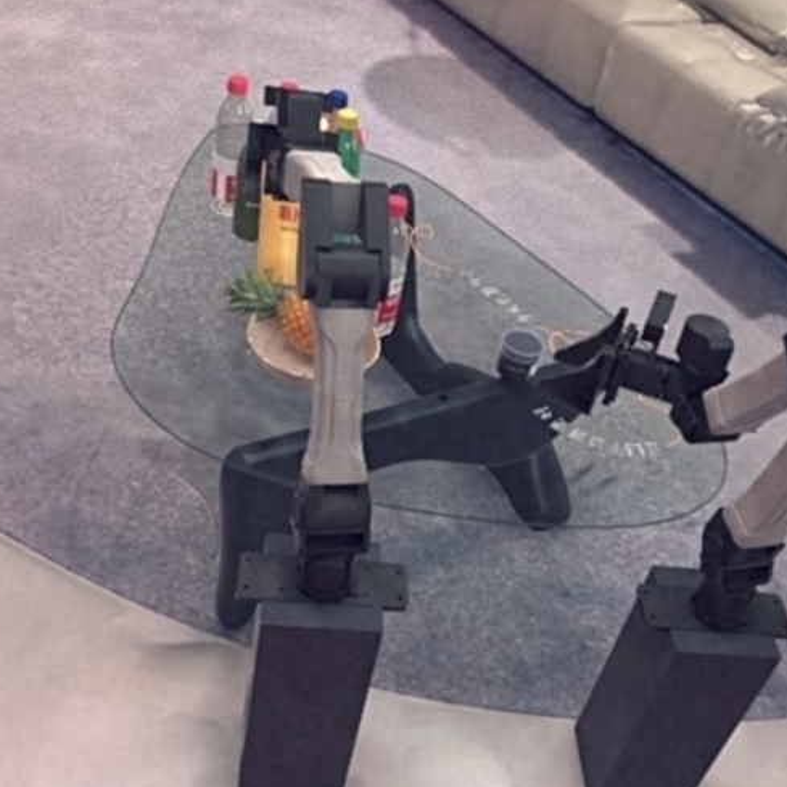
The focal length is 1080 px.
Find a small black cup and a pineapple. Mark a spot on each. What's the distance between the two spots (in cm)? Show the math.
Small black cup: pixel (517, 348), depth ≈ 160.7 cm
Pineapple: pixel (298, 324), depth ≈ 152.2 cm
Gap in the image plane ≈ 31.3 cm
Depth gap = 160.7 - 152.2 = 8.5 cm
Distance = √(gap in the image plane² + depth gap²) = √(31.3² + 8.5²) = 32.4 cm
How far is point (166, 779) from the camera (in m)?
1.462
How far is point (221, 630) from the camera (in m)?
1.655
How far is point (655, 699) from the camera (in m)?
1.380
